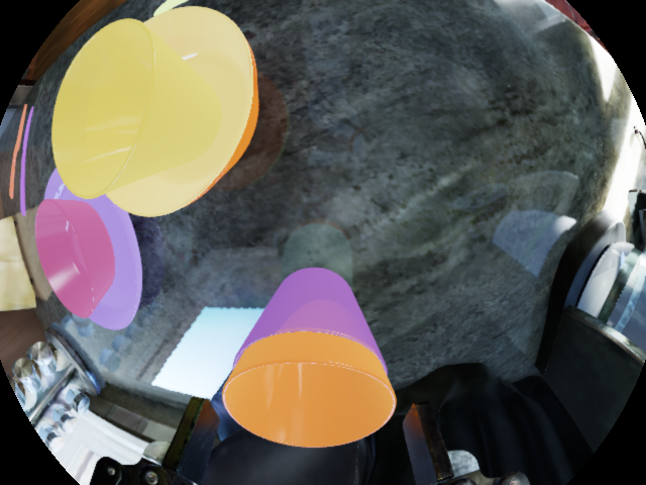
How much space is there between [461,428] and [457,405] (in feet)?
0.125

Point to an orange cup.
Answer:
(279, 386)

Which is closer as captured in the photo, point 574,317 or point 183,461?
point 183,461

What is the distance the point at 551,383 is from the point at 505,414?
88mm

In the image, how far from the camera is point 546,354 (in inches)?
7.77

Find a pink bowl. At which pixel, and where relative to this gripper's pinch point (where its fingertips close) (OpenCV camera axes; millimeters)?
[91,255], offset (-182, -60, 34)

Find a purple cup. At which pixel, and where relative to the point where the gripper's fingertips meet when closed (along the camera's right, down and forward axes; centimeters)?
[299, 308], offset (-0.5, -4.0, 1.2)

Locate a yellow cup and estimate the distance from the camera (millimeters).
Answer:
(146,127), 57 millimeters

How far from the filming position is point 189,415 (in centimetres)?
6.5

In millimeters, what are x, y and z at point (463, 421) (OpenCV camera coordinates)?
(187, 238, 211)

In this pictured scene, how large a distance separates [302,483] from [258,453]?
55mm

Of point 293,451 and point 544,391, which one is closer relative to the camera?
point 293,451

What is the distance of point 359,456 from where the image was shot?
0.574 feet

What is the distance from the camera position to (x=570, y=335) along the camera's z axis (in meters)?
0.147

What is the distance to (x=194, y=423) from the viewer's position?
0.204ft

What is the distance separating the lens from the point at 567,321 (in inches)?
6.01

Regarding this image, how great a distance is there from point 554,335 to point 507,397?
0.123 meters

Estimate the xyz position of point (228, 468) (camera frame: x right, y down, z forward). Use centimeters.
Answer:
(-9.3, 22.2, 14.4)

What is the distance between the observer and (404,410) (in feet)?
0.678

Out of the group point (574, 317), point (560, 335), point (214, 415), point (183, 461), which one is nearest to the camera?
point (183, 461)

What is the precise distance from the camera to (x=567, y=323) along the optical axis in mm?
153
